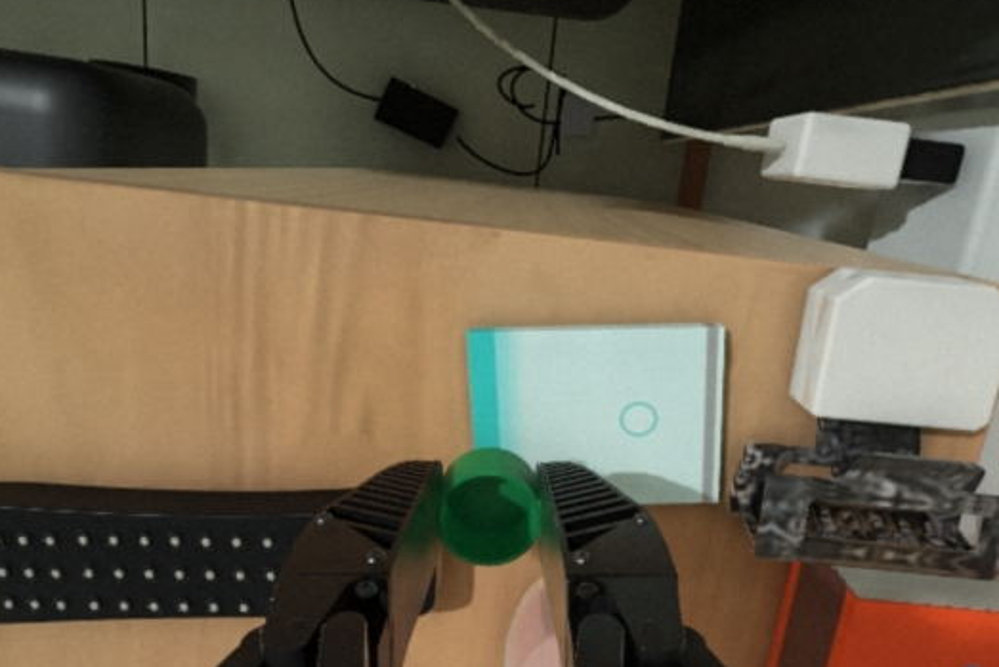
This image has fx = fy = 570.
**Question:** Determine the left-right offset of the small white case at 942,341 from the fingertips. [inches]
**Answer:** Right 5.7 inches.

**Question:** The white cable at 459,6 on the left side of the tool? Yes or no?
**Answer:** Yes.

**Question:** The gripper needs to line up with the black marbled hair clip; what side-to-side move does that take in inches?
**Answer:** Right 5.1 inches.

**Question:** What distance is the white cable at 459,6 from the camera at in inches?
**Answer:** 11.5 inches.

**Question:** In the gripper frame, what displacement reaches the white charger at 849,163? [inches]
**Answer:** Right 5.9 inches, up 4.2 inches, forward 3.3 inches.

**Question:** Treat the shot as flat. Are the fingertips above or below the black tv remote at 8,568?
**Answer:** Above.

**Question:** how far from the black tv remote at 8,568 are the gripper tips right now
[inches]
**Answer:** 7.2 inches.

